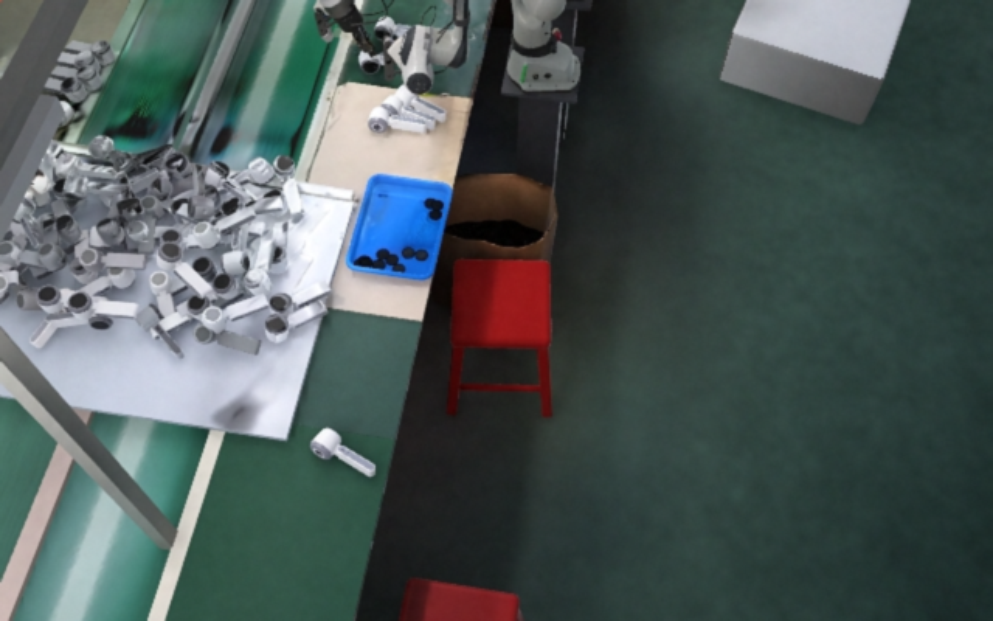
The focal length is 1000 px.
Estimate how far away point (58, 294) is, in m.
2.537
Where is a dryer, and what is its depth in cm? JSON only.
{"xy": [76, 87], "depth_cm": 299.3}
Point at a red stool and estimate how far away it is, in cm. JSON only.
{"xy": [497, 309], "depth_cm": 300.8}
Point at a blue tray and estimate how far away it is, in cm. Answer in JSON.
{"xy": [387, 218], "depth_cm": 281.2}
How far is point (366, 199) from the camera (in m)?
2.812
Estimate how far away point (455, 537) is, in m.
3.136
